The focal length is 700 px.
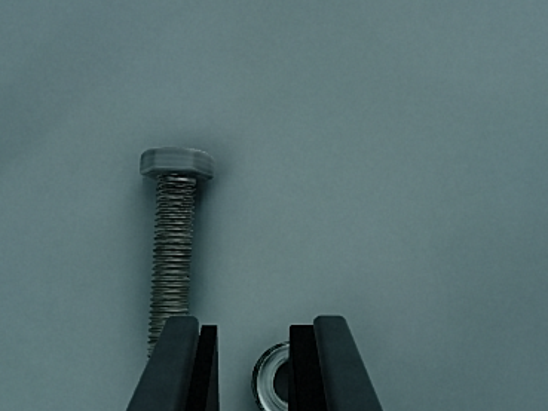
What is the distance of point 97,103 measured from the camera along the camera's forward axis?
7.32 inches

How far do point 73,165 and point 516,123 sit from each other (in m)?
0.12

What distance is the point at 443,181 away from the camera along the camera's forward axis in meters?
0.18

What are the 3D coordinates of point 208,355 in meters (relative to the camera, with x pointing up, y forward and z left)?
(-0.017, 0.079, 0.008)

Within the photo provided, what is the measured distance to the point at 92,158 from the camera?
183 millimetres

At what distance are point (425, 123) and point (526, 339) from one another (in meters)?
0.06

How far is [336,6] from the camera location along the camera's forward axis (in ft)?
0.63

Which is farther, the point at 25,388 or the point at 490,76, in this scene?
the point at 490,76

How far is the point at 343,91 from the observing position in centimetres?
18.8

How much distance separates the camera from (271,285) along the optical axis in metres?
0.18

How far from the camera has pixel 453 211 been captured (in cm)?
18.1

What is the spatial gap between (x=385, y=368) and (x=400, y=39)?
0.09m

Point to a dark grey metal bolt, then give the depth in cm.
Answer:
[170,165], 16.5 cm

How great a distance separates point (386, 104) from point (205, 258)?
6.3 cm

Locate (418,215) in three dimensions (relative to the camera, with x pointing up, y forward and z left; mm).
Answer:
(-3, 181, -37)

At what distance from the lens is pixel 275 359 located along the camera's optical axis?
163mm
